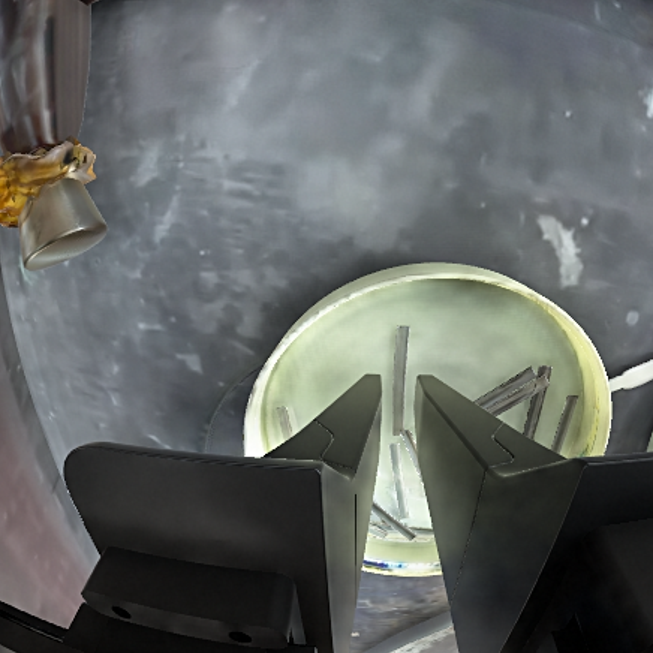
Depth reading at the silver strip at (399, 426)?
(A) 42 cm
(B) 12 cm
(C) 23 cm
B
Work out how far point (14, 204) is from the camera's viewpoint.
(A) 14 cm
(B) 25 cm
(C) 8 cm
C
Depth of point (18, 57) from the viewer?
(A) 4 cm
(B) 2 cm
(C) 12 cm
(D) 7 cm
D
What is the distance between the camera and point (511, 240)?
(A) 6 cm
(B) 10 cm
B
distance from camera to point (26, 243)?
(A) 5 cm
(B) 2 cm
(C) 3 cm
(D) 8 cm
D
